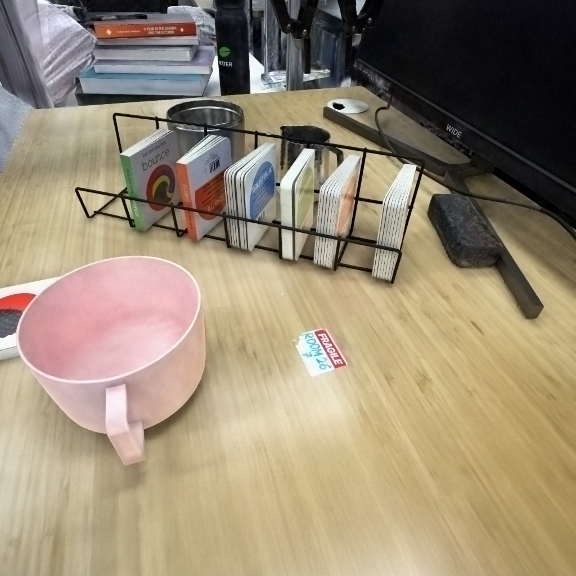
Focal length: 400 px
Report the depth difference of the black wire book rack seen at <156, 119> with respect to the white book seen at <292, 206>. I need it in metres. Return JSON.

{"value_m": 0.088}

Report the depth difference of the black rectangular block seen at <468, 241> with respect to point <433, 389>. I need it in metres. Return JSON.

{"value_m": 0.113}

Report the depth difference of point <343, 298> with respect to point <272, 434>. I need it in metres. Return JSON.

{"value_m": 0.116}

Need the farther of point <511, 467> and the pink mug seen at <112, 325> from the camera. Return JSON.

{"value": "pink mug seen at <112, 325>"}

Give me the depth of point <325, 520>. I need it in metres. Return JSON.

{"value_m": 0.268}

